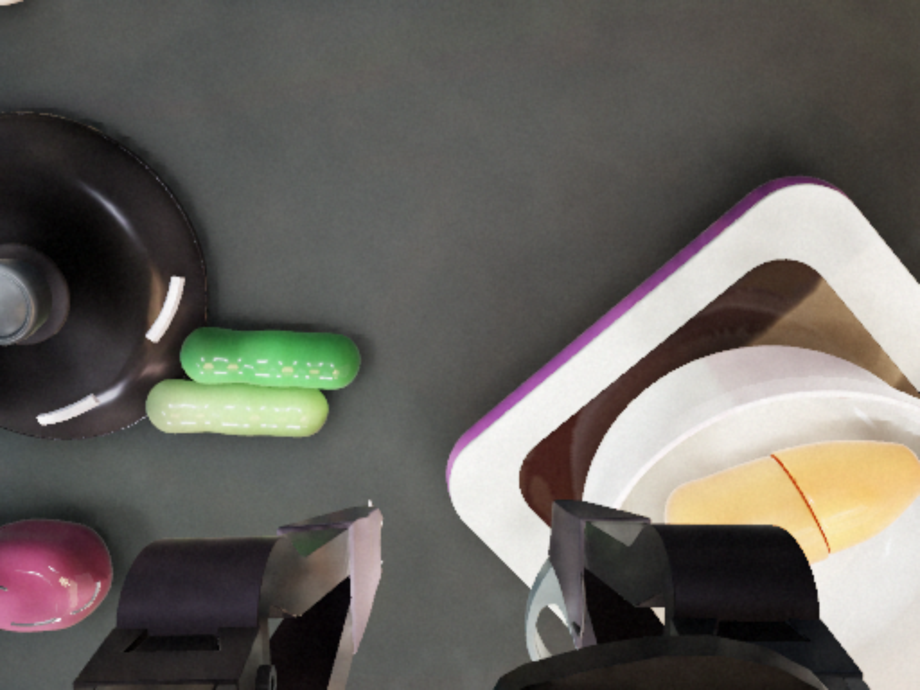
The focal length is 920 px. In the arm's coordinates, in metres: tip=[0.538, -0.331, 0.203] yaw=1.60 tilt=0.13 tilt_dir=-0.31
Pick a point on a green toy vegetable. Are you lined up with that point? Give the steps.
Green toy vegetable: pixel (336, 351)
Where the gripper would land: (480, 355)
Error right in the picture ~ -0.048 m
Error up in the picture ~ 0.004 m
Picture right, in the arm's axes = (cos(yaw), sin(yaw)) = (cos(1.60), sin(1.60)) = (-0.029, 1.000)
Picture up, in the arm's axes = (-sin(yaw), cos(yaw)) = (-1.000, -0.029)
Move = error right * picture right + error up * picture up = -0.048 * (-0.029, 1.000) + 0.004 * (-1.000, -0.029) = (-0.003, -0.048) m
Target = tip + move = (0.538, -0.331) + (-0.003, -0.048) = (0.535, -0.379) m
Length of the move = sqrt((-0.003)**2 + (-0.048)**2) = 0.048 m
Lined up (within 0.02 m)? 0.048 >= 0.02, so no
